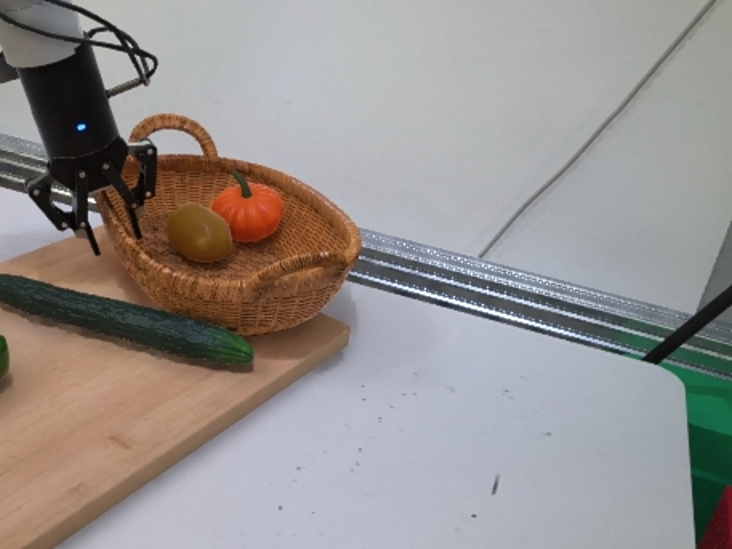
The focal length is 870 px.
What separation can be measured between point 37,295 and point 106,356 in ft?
0.318

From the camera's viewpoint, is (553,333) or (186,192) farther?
(553,333)

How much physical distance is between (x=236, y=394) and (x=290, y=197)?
366 millimetres

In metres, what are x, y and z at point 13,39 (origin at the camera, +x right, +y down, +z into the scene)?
(-0.311, -0.209, 0.745)

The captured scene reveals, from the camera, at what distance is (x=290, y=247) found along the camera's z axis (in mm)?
1054

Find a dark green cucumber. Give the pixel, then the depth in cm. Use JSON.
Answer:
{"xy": [64, 303], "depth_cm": 83.0}

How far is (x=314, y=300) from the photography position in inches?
34.12

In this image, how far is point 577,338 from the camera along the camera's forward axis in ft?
3.819

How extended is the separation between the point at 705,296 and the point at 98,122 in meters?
0.794

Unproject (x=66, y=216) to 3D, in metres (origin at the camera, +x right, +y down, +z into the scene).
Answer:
(-0.309, -0.060, 0.876)

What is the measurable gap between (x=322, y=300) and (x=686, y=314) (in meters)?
0.540

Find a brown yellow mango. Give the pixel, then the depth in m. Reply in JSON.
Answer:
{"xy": [186, 228], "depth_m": 0.975}

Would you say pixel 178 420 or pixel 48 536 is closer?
pixel 48 536

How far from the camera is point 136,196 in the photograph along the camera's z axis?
2.959 feet

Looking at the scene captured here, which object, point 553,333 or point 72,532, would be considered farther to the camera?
point 553,333

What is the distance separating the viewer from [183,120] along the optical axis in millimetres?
1093

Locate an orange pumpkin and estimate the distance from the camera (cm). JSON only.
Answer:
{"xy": [245, 223], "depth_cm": 102.0}

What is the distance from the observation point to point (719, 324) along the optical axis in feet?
3.821

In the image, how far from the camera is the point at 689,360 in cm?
114.3

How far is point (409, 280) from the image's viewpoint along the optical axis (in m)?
1.211
